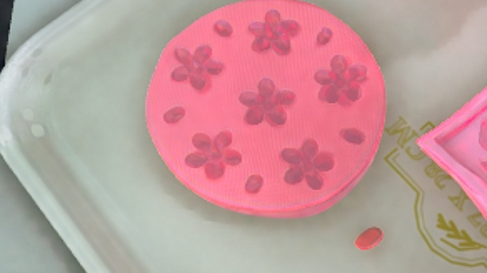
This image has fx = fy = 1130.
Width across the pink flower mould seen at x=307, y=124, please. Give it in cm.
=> I'd estimate 10.6 centimetres.
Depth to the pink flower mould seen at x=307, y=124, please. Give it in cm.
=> 49.4 centimetres.
